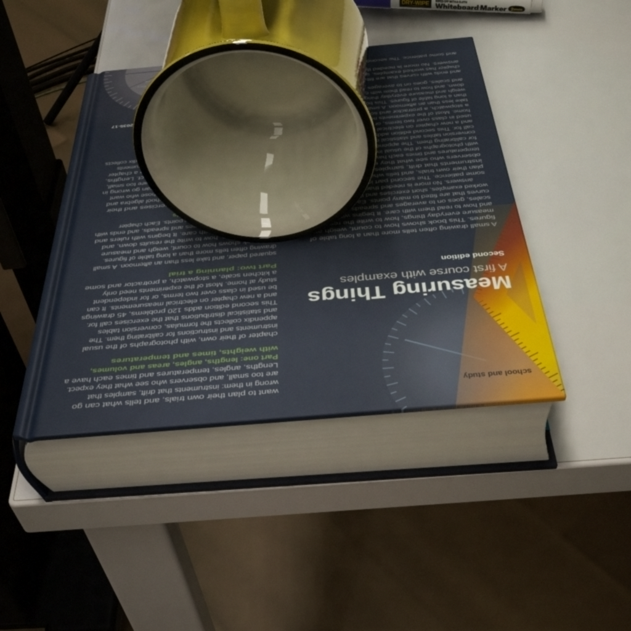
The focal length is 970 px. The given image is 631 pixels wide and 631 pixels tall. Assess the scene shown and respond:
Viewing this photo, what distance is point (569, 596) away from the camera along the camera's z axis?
1.104 m

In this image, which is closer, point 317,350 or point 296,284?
point 317,350

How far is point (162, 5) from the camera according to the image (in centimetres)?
64.0

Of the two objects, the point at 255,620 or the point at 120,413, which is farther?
the point at 255,620

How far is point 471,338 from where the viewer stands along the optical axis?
0.374 metres

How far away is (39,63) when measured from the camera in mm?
1896

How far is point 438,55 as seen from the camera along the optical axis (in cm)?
49.9

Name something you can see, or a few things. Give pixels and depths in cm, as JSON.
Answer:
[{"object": "yellow mug", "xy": [260, 136], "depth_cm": 46.1}]

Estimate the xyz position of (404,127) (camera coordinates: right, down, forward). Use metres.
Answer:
(0.043, -0.090, 0.462)

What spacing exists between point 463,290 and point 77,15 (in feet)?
5.977

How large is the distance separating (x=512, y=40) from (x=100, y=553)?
378 millimetres

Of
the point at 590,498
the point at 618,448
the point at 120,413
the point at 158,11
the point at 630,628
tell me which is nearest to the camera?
the point at 120,413

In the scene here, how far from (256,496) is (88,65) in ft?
4.740

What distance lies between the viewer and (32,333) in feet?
4.678

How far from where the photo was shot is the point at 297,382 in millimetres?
366

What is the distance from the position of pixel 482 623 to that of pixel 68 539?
473mm

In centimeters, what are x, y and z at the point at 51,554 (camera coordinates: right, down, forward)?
(-29.0, 26.2, 105.9)

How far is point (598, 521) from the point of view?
3.820ft
